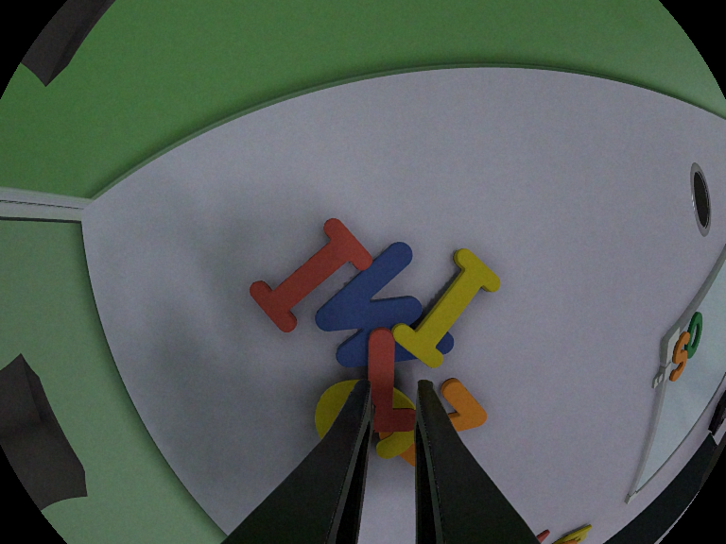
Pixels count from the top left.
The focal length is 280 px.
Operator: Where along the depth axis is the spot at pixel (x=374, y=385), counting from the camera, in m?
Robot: 0.097
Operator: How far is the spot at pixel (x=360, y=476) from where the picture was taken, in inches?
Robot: 2.9
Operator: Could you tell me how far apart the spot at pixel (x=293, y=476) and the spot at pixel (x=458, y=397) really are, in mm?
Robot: 80
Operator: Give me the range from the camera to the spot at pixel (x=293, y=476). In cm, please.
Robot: 4.7
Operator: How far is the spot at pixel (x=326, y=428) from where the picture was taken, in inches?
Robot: 4.0
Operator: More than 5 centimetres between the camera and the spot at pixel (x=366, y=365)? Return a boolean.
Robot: true
